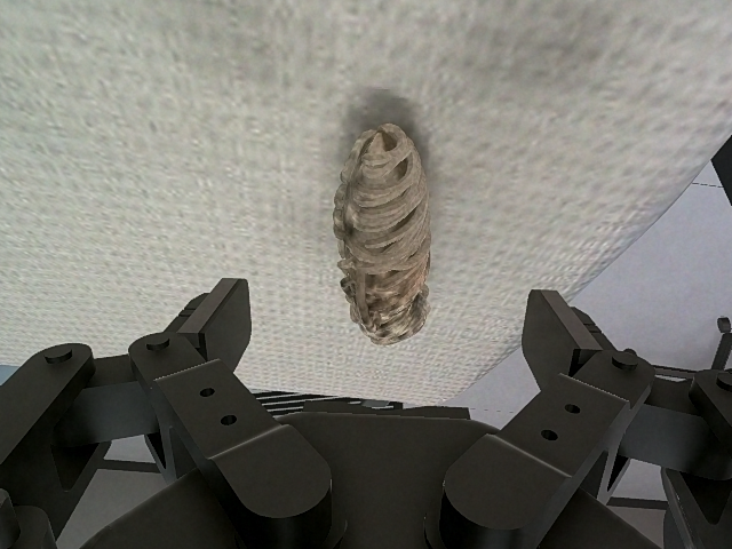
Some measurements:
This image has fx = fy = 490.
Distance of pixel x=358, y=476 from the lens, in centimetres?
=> ~7.4 cm
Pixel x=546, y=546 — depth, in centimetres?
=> ~6.4 cm
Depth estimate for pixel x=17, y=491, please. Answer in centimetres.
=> ~7.8 cm
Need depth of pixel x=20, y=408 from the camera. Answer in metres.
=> ~0.086 m
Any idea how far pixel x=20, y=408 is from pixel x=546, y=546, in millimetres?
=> ~88 mm
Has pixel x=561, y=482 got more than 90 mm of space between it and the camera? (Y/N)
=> N
